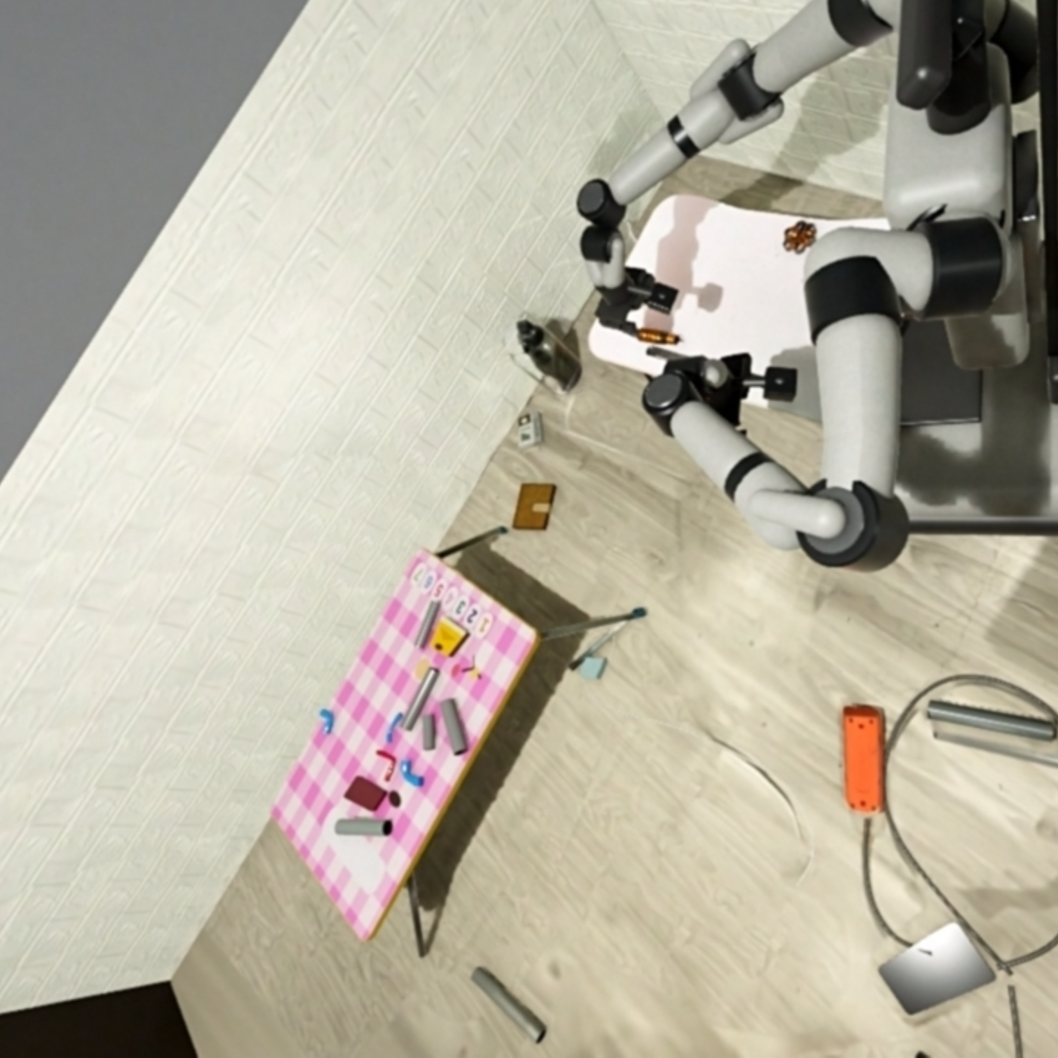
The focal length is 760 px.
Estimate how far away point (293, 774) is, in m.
1.601
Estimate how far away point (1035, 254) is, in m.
0.859
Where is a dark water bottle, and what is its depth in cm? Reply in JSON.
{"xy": [556, 372], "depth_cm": 183.2}
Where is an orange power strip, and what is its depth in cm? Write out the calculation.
Location: (868, 794)
Opposite edges: (862, 707), (862, 811)
Size in the image = 811 - 707 = 104 px
True size ≈ 16.6 cm
Depth = focal length × true size / size in the image = 760 × 16.6 / 104 = 121.3 cm
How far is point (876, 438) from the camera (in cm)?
69.7
